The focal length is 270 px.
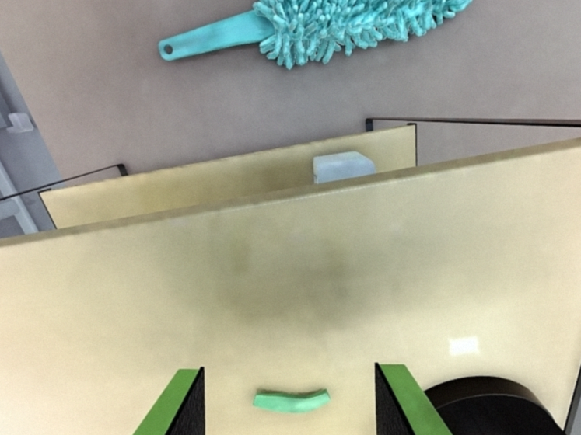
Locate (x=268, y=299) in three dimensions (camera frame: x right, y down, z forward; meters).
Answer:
(-0.009, 0.035, 0.117)

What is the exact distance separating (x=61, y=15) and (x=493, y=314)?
22.15 inches

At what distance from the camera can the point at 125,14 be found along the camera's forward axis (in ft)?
1.19

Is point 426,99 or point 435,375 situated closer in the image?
point 435,375

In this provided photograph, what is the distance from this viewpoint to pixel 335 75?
394 mm

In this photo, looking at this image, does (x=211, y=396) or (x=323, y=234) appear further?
(x=211, y=396)

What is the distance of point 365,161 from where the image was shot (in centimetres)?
21.2

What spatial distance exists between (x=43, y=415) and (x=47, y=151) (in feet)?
5.09

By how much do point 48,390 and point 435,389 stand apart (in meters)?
0.19

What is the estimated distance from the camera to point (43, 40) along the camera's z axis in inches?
14.60

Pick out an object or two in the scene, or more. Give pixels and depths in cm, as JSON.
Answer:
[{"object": "green scrap", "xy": [273, 403], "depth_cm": 13.4}, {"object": "teal duster", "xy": [316, 18], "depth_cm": 32.3}]

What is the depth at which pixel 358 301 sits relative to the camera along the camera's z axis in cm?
11.8

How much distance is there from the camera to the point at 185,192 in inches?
11.17

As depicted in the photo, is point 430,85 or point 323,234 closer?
point 323,234

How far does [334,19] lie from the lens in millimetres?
335

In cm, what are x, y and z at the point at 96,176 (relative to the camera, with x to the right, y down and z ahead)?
(-31.6, -6.7, 43.9)

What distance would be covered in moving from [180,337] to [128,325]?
2.3 centimetres

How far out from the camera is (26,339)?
122 mm
